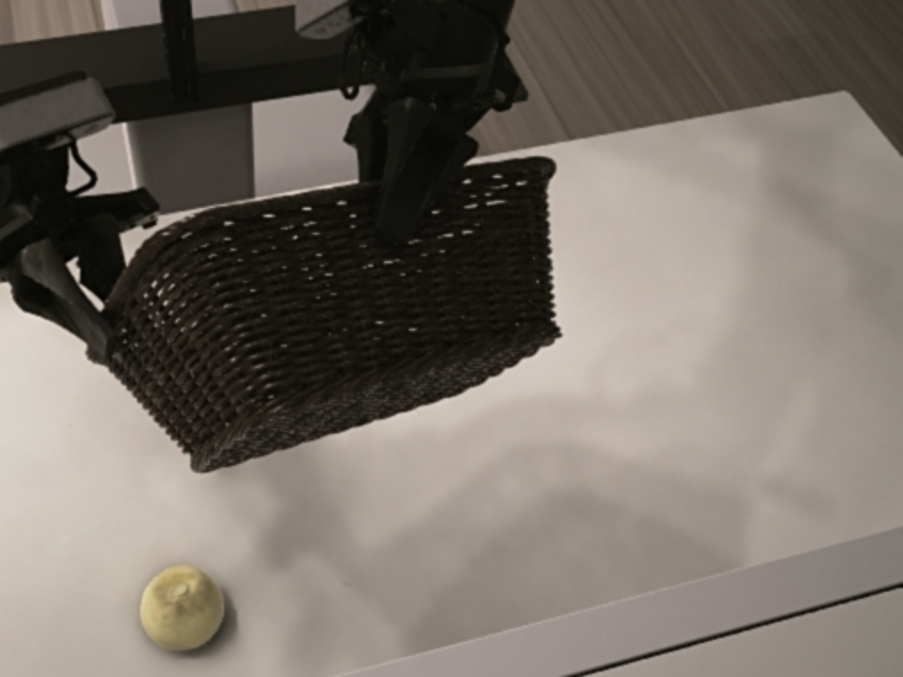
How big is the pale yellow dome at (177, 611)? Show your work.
Actual span ≈ 6.1 cm
Opposite edges: (152, 637), (211, 579)
Span in pixels = sqrt((211 - 152)^2 + (637 - 579)^2) = 83 px
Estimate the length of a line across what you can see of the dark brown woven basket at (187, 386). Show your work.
Actual span ≈ 28.6 cm
Opposite edges: (110, 371), (549, 235)
Span in pixels = sqrt((549 - 110)^2 + (371 - 235)^2) = 460 px
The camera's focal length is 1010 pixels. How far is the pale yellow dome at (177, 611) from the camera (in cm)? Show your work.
Distance = focal length * actual span / span in pixels = 1010 * 6.1 / 83 = 74.2 cm
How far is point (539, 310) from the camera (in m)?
0.63
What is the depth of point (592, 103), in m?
2.28
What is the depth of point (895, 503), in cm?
88.4
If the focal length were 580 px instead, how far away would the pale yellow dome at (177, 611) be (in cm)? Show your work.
Distance = focal length * actual span / span in pixels = 580 * 6.1 / 83 = 42.6 cm
